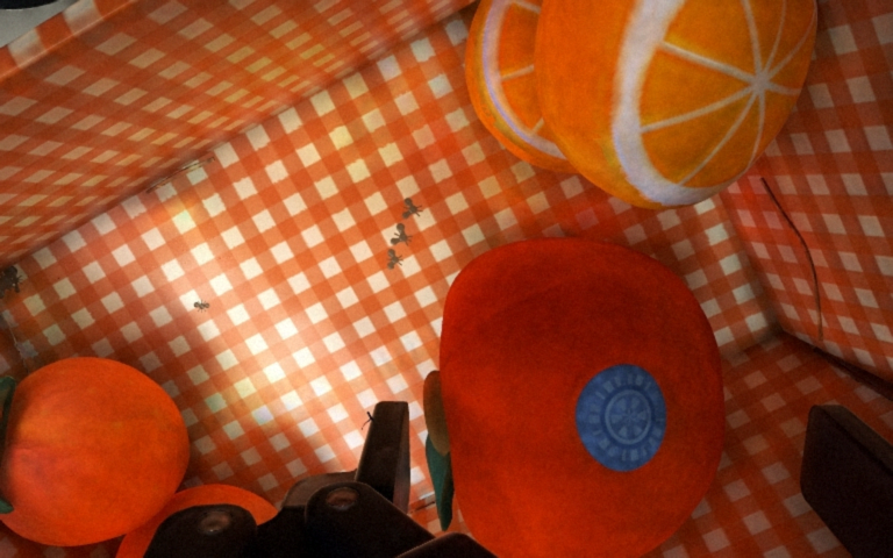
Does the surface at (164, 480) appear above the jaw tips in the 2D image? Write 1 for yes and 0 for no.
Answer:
0
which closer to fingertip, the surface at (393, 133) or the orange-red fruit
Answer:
surface at (393, 133)
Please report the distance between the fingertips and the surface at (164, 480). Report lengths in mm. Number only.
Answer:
116
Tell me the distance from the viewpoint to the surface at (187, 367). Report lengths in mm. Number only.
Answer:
226
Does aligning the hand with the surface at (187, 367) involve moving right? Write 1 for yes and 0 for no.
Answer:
0
